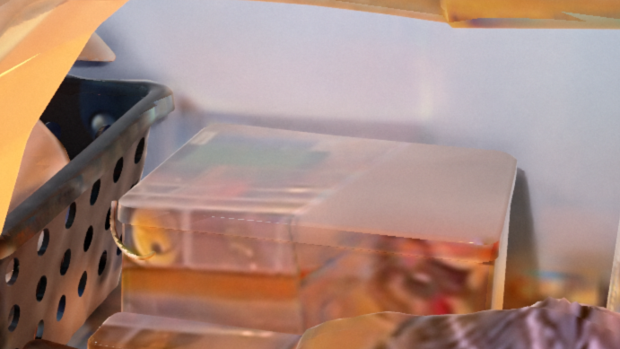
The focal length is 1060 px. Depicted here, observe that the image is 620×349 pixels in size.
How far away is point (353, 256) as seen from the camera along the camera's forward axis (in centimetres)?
37.9

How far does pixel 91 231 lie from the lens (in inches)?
17.62

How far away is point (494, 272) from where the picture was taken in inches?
14.72

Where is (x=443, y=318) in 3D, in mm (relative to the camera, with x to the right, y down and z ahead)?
(42, 45, 331)

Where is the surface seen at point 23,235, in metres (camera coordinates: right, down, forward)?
(-0.093, 0.020, 0.350)

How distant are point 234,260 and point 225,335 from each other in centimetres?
2.7

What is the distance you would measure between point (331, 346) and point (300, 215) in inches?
2.62

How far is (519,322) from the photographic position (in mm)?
309

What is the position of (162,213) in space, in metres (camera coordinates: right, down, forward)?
(-0.054, 0.015, 0.397)

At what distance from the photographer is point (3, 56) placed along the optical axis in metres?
0.15

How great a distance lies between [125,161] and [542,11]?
0.37 m

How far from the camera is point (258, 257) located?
0.39 metres

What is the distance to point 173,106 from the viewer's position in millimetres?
489

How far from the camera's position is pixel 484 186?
415 mm

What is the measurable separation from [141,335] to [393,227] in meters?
0.10

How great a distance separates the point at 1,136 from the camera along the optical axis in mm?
199

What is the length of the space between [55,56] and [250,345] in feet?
0.67
